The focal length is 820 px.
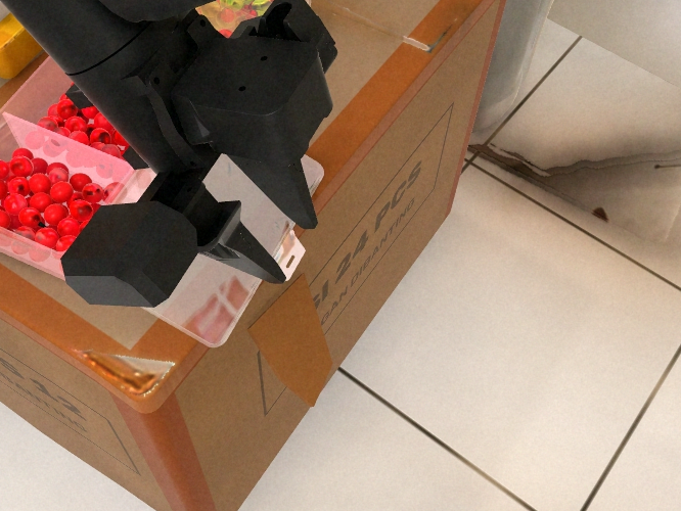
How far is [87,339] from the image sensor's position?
0.447 m

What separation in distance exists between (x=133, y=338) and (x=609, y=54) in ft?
2.718

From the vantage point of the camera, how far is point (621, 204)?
3.076ft

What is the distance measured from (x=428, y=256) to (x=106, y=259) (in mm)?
574

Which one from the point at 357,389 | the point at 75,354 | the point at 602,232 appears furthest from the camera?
the point at 602,232

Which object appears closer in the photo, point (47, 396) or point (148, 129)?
point (148, 129)

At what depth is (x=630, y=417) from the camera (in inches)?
31.64

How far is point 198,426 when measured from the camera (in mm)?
526

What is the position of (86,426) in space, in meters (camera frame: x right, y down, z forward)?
(-0.185, 0.125, 0.602)

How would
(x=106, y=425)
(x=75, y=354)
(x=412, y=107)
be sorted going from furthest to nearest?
(x=412, y=107) > (x=106, y=425) > (x=75, y=354)

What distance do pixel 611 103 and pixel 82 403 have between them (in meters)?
0.755

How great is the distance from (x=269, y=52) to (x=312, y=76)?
0.081ft

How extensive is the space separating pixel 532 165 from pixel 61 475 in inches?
23.92

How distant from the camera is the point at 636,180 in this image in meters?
0.957

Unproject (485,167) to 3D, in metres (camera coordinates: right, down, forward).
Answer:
(0.169, -0.104, 0.959)

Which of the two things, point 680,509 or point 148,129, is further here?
point 680,509

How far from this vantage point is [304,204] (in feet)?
1.502

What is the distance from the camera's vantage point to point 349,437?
2.569ft

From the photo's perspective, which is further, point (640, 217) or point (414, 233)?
point (640, 217)

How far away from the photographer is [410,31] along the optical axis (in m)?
0.580

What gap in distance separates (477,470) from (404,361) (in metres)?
0.127

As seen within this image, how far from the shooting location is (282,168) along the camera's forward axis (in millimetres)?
443

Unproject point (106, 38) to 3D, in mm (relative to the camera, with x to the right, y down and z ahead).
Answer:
(-99, -92, 347)
